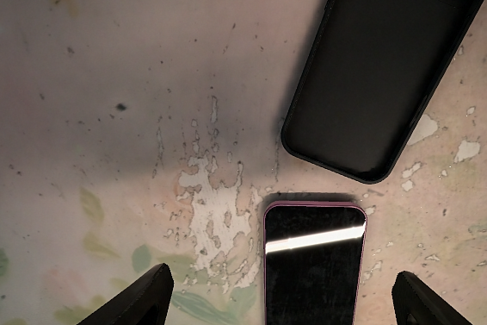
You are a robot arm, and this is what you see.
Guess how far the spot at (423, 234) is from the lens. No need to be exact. 18 centimeters
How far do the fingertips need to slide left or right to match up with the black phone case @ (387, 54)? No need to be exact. Right: 6 centimeters
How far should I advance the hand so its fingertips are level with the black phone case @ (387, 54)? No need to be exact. 11 centimeters
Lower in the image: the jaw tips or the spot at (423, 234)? The jaw tips
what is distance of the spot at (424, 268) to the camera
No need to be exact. 19 centimeters
